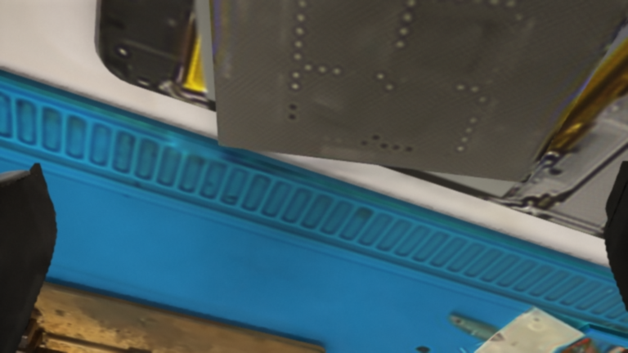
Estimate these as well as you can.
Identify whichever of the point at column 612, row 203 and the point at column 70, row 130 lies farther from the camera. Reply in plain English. That's the point at column 70, row 130.
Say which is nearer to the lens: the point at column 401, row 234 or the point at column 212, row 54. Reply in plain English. The point at column 212, row 54, I think.
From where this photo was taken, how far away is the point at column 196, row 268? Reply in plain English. I'd say 180 mm.
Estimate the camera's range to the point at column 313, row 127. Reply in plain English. It's roughly 124 mm from the lens.
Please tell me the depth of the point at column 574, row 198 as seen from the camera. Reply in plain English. Estimated at 138 mm.
